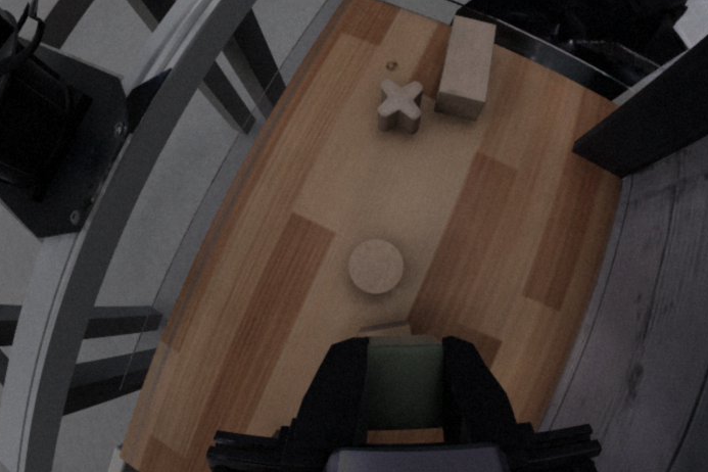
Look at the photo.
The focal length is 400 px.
How wide is the plain wooden cylinder where the fingers would close on it (m)?
Answer: 0.028 metres
How far from the camera would you say the plain wooden cylinder is (m)?
Answer: 0.203 metres
